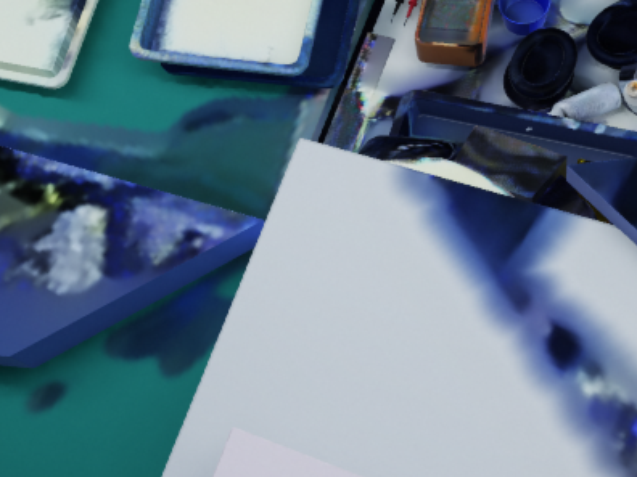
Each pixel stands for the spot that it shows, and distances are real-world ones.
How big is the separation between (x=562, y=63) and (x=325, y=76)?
12.35 inches

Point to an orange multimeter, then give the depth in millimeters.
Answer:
[459, 21], 1410 millimeters

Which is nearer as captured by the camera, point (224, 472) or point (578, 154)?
point (224, 472)

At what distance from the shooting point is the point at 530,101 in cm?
141.3

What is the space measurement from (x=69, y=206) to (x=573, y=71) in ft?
2.21

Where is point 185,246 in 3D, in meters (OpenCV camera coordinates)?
(-0.170, 0.010, 1.383)

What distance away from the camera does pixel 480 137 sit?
4.292 ft

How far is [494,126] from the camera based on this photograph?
140.4cm

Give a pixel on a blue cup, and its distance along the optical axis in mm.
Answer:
(526, 0), 1460 mm

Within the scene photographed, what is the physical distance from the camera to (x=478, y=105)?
1.39m

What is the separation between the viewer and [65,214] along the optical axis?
4.694 feet

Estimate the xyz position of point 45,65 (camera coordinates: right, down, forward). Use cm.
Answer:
(-39.1, -24.9, 153.5)

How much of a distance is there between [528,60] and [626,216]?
0.37 metres

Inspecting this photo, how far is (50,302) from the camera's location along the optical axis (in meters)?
1.39

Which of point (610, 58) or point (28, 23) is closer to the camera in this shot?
point (610, 58)

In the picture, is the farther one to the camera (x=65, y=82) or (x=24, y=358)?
(x=65, y=82)

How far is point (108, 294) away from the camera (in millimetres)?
1378

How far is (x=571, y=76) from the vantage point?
4.584 ft

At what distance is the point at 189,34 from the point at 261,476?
0.70 meters
